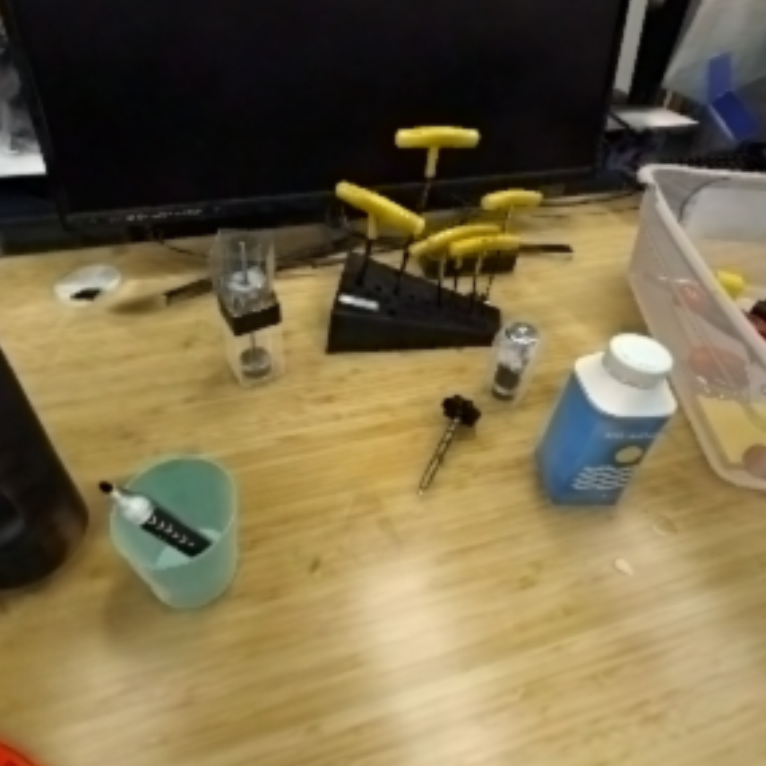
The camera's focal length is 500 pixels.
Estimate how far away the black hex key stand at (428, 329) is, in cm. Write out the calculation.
Real span ~ 17.8 cm
Opposite edges: (333, 300), (485, 346)
Span in pixels = sqrt((485 - 333)**2 + (346 - 300)**2) = 159 px
Distance = focal length * real span / span in pixels = 500 * 17.8 / 159 = 56.0 cm
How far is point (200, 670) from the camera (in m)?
0.32
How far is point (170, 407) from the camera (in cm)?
48.5
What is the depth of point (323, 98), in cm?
60.0
